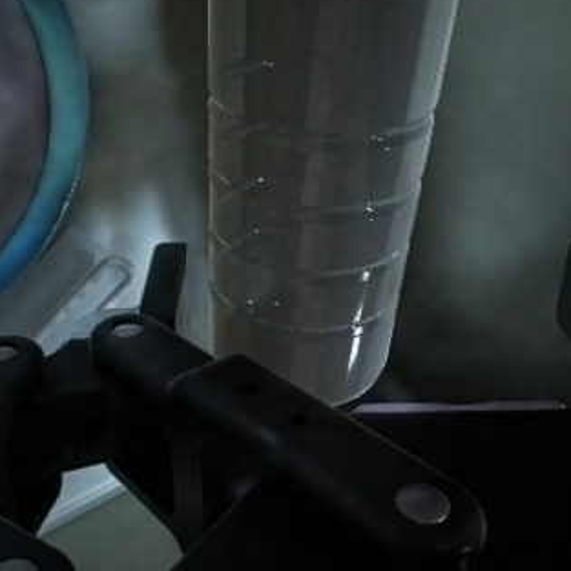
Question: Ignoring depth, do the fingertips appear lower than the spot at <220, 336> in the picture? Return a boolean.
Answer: False.

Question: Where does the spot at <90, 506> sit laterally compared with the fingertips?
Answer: Close to 98 millimeters to the left.

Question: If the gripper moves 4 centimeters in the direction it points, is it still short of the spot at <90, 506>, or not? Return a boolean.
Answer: true

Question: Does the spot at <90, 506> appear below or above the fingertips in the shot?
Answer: The spot at <90, 506> appears below the fingertips in the shot.

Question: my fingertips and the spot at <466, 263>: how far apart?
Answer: 85 millimeters in a straight line.

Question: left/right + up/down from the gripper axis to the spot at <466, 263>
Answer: Move the gripper 48 millimeters to the right and 31 millimeters down.

